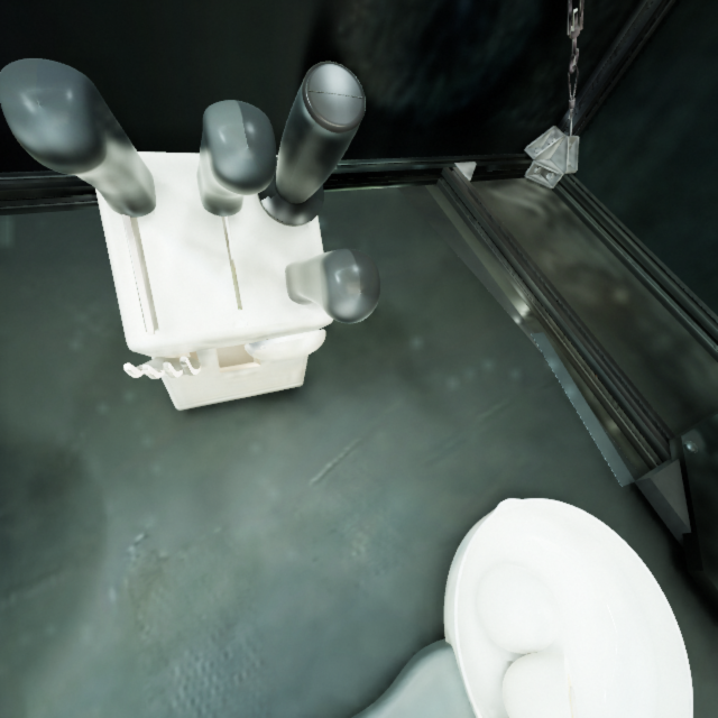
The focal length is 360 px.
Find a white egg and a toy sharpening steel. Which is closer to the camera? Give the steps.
White egg: at (512, 624), depth ≈ 16.9 cm
Toy sharpening steel: at (331, 128), depth ≈ 7.8 cm
Compare the depths: 7.8 < 16.9
Answer: toy sharpening steel
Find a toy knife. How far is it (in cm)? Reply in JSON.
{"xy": [73, 104], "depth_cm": 6.2}
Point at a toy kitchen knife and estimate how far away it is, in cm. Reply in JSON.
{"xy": [240, 137], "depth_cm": 7.2}
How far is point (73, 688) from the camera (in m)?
0.14
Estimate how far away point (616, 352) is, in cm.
32.2
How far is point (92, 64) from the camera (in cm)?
22.4
